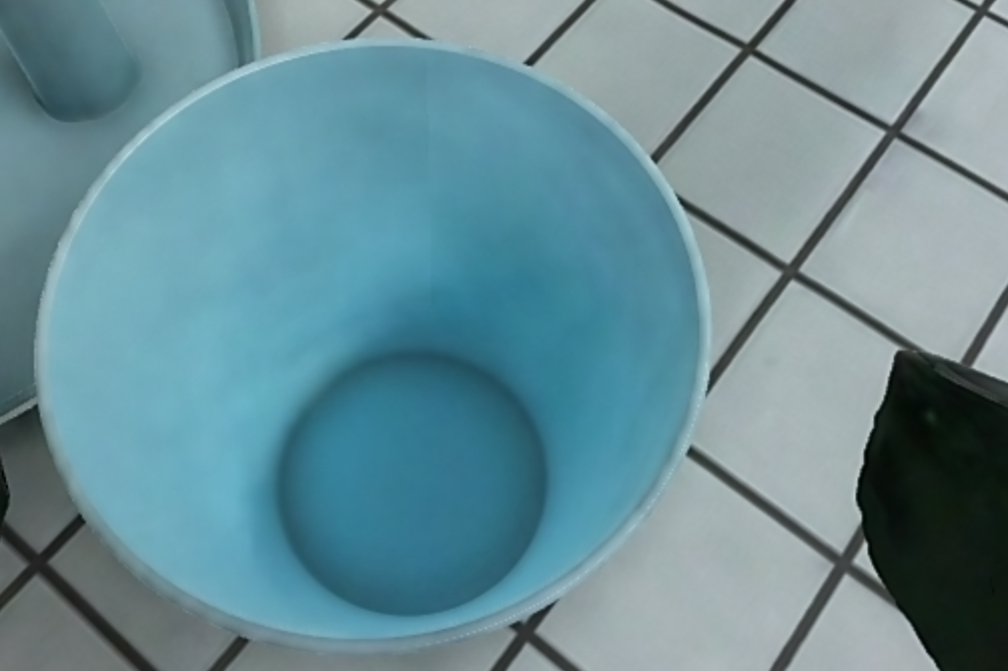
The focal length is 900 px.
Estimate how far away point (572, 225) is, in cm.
13.1
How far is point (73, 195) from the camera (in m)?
0.20
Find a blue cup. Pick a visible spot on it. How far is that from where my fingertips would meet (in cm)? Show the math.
Where the fingertips would meet: at (452, 422), depth ≈ 10.5 cm
Blue cup: at (465, 337), depth ≈ 17.5 cm
Forward = object depth − fingertip depth = 17.5 − 10.5 = 7.0 cm
Right of the fingertips ≈ 0.2 cm
Down from the fingertips ≈ -0.7 cm
Total distance = √(forward² + right² + down²) = √(7.0² + 0.2² + (-0.7)²) = 7.0 cm
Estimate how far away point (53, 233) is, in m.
0.20
